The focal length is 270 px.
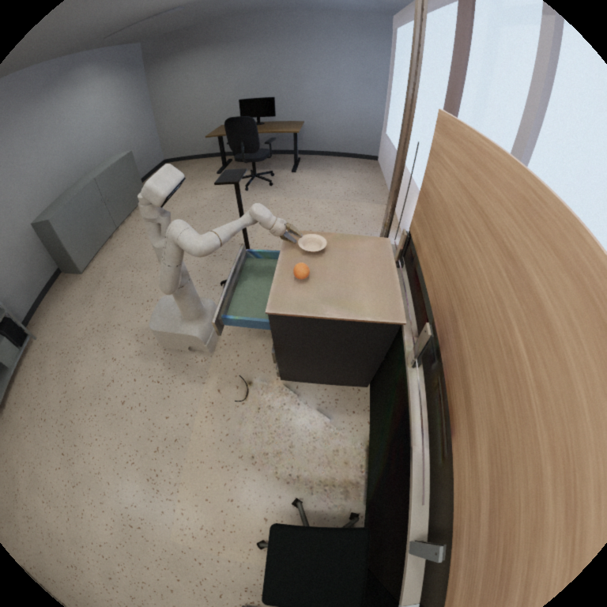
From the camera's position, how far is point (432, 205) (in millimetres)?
1099

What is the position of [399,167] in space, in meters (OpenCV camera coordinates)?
(0.511, -0.726, 1.228)

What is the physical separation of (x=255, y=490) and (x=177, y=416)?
747 millimetres

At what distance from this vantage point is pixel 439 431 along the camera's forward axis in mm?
867

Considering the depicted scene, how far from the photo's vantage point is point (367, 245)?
1.457 meters

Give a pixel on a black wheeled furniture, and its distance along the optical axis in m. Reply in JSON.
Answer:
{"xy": [235, 176], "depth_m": 1.686}

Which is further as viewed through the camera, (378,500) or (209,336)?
(209,336)

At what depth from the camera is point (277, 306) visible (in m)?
1.185

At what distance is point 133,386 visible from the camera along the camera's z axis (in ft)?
5.682

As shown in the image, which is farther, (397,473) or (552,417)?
(397,473)

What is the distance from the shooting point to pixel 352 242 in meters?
1.473

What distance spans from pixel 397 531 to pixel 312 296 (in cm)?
109.7

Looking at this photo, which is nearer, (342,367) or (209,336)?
(342,367)

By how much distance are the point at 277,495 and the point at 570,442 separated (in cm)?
153.9

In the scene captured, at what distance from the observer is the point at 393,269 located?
133.7 cm

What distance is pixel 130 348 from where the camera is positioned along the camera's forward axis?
6.377ft

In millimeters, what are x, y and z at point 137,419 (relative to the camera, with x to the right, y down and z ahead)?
(-1229, 855, 1572)

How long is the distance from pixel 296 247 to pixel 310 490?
4.744 ft

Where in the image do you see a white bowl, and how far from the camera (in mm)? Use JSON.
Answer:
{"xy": [313, 243], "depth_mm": 1459}

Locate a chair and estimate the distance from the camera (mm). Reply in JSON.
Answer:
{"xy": [323, 570], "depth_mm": 709}
